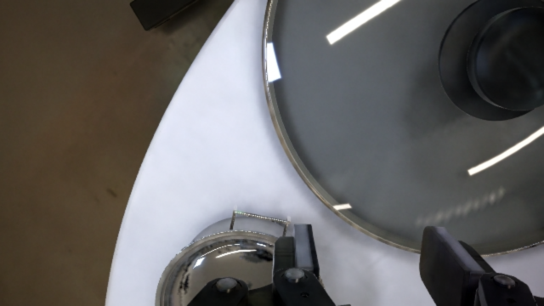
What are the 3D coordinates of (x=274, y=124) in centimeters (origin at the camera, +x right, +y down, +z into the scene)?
(0.1, -1.7, 25.4)

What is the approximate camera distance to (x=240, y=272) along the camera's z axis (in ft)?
0.794

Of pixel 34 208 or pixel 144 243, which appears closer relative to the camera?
pixel 144 243

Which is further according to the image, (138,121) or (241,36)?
(138,121)

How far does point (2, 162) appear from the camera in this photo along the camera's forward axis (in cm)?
103.3

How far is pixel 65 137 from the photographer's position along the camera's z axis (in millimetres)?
1015

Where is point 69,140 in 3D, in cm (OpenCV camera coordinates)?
(-47.2, -2.9, 101.7)

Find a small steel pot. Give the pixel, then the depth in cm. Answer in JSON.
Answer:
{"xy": [270, 230], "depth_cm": 26.2}

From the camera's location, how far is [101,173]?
1035mm

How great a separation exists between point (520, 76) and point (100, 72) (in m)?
0.937

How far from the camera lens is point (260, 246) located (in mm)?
243

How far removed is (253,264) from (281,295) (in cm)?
13.4

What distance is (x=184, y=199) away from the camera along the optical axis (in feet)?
0.907

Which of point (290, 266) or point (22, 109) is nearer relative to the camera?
point (290, 266)

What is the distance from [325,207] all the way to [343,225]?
0.67 inches

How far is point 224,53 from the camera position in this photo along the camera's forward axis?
254mm

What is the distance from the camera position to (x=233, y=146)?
0.878 ft

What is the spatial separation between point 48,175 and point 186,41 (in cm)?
46.3
